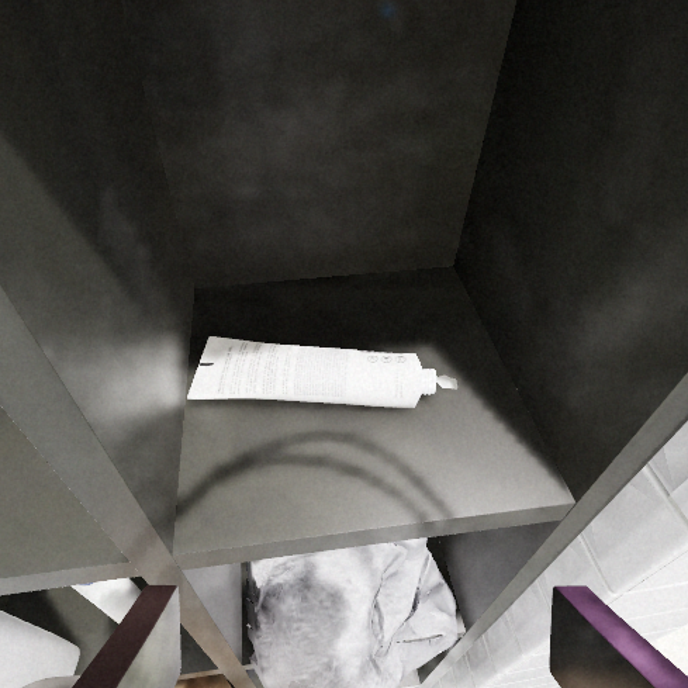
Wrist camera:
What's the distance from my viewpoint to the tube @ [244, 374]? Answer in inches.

It's about 10.3 in away.

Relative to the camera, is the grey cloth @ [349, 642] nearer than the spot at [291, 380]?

no

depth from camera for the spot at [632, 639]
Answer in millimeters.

It's roughly 85 mm from the lens.

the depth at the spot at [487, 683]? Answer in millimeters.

Depth: 426 mm.

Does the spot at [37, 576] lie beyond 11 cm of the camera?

yes

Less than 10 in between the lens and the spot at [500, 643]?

no

